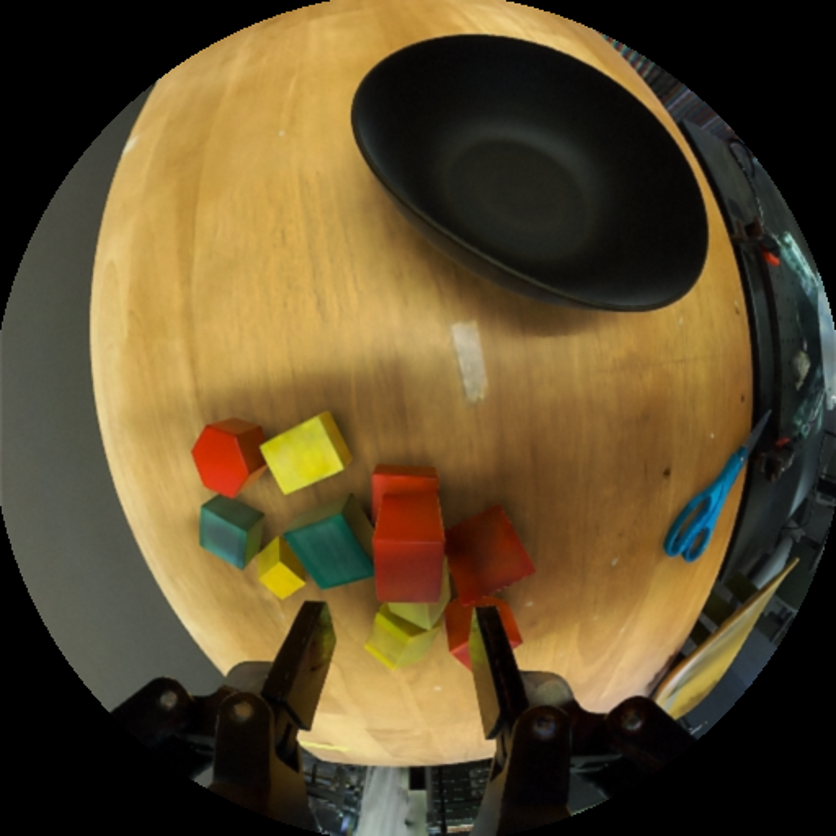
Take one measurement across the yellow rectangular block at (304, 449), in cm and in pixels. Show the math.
Physical size: about 2.8 cm
Edge pixels: (293, 427), (320, 480)
Size in pixels = sqrt((320 - 293)^2 + (480 - 427)^2) = 59 px
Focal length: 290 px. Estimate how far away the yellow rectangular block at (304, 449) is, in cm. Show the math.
Distance = focal length * physical size / size in pixels = 290 * 2.8 / 59 = 13.8 cm
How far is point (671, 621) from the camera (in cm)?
19.1
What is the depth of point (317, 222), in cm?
13.3
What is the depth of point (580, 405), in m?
0.150
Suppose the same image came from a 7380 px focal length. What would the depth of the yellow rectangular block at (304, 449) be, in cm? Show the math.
Distance = focal length * physical size / size in pixels = 7380 * 2.8 / 59 = 350.2 cm
